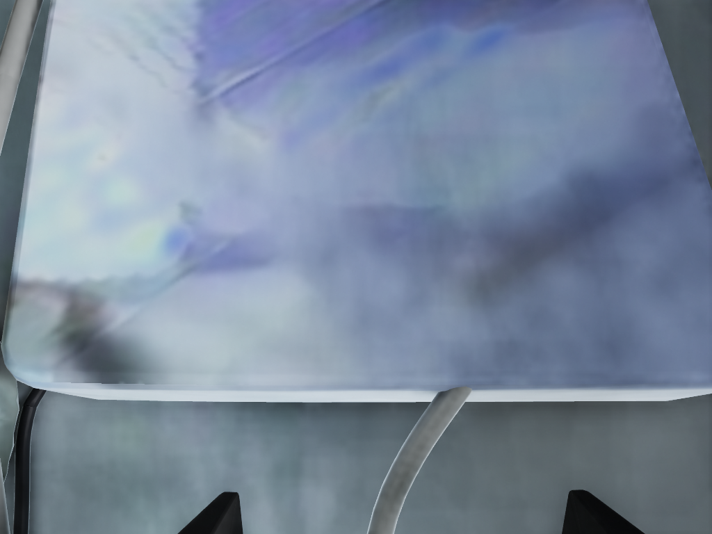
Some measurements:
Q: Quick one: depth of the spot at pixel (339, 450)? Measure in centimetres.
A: 13.9 centimetres
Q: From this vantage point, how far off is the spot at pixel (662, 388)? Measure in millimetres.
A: 107 millimetres
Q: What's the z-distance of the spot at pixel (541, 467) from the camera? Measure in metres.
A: 0.137 metres
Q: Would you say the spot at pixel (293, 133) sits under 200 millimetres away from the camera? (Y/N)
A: Y
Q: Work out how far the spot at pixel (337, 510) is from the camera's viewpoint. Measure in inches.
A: 5.3 inches
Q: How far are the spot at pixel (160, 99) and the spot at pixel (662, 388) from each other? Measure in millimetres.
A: 116 millimetres
